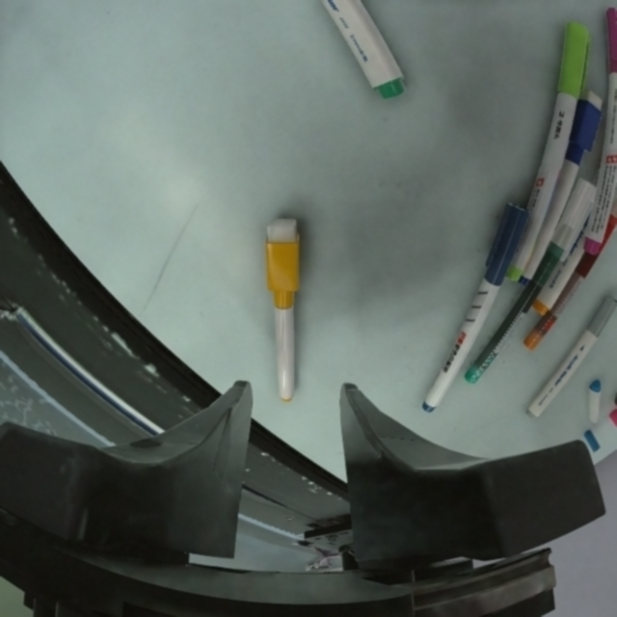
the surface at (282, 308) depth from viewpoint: 14.6 centimetres
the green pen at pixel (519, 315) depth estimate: 15.3 centimetres
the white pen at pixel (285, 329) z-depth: 15.3 centimetres
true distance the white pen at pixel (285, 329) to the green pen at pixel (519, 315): 13.1 centimetres
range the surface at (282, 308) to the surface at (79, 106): 13.7 centimetres
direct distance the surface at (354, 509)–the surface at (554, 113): 19.3 centimetres
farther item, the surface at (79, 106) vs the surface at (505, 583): the surface at (79, 106)
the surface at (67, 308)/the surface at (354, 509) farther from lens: the surface at (67, 308)
